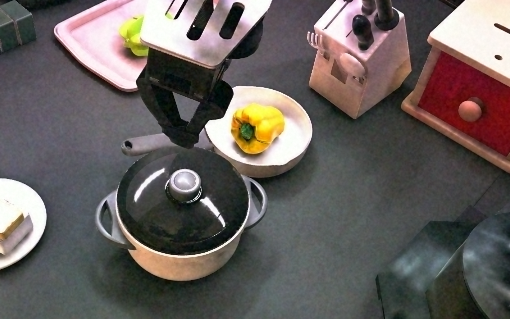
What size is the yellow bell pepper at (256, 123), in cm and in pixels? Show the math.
Physical size ≈ 5.5 cm
Edge pixels: (237, 143), (273, 107)
Size in pixels = √((273 − 237)² + (143 − 107)²) = 51 px
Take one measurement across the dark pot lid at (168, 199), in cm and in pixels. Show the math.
Physical size ≈ 11.2 cm
Edge pixels: (116, 196), (248, 204)
Size in pixels = √((248 − 116)² + (204 − 196)²) = 132 px
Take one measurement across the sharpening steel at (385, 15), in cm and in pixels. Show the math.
Physical size ≈ 2.4 cm
Edge pixels: (375, 15), (398, 15)
Size in pixels = 398 − 375 = 23 px
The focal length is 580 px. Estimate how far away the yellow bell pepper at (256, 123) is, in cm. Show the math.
Distance from the camera = focal length × physical size / size in pixels = 580 × 5.5 / 51 = 62.5 cm
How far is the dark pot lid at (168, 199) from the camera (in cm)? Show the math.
Distance from the camera = focal length × physical size / size in pixels = 580 × 11.2 / 132 = 49.2 cm
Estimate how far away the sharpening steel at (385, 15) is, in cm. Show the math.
Distance from the camera = focal length × physical size / size in pixels = 580 × 2.4 / 23 = 60.5 cm
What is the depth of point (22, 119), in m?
0.623
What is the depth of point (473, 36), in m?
0.623
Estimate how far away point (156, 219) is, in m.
0.481
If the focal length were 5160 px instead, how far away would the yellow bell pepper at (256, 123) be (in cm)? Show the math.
Distance from the camera = focal length × physical size / size in pixels = 5160 × 5.5 / 51 = 556.5 cm
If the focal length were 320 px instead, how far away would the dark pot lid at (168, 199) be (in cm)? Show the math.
Distance from the camera = focal length × physical size / size in pixels = 320 × 11.2 / 132 = 27.2 cm
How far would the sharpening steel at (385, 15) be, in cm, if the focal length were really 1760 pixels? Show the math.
Distance from the camera = focal length × physical size / size in pixels = 1760 × 2.4 / 23 = 183.7 cm
